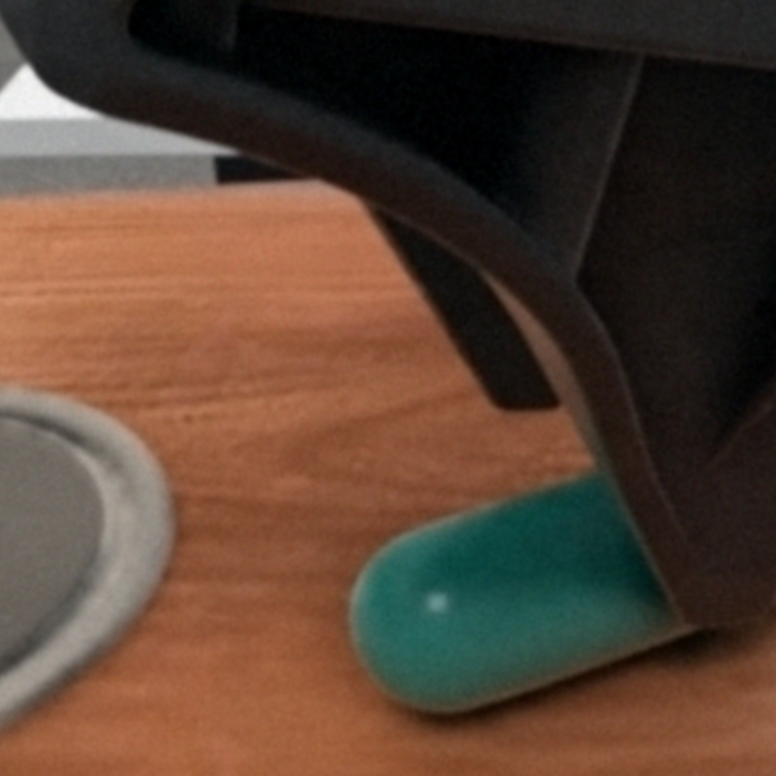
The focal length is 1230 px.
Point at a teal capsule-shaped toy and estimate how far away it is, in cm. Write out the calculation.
Location: (553, 583)
Opposite edges: (478, 507), (541, 685)
Apparent size = √((541 - 478)² + (685 - 507)²) = 189 px
Actual size ≈ 2.5 cm
Depth = focal length × actual size / apparent size = 1230 × 2.5 / 189 = 16.3 cm
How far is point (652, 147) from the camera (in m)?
0.102
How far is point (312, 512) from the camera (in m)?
0.204
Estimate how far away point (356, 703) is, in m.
0.170
